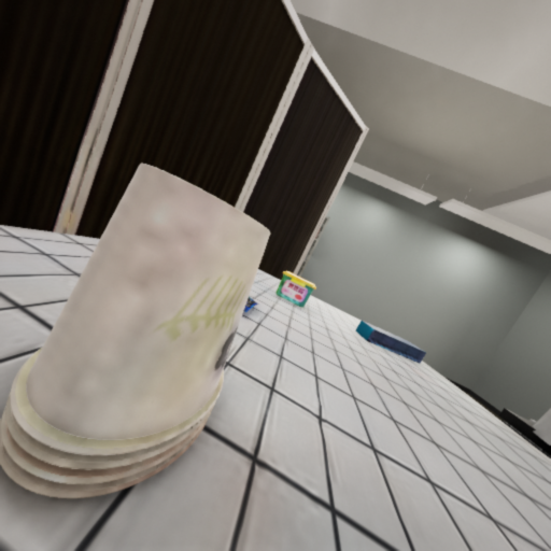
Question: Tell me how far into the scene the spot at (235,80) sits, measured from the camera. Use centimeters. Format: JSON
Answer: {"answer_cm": 69.6}

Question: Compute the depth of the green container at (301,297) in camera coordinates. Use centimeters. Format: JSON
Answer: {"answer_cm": 41.8}

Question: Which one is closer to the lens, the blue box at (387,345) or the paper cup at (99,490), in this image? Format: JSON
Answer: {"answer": "paper cup"}

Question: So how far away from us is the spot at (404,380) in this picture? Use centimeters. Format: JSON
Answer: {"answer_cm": 27.2}

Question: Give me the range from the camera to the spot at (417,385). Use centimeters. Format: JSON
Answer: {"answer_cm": 27.5}

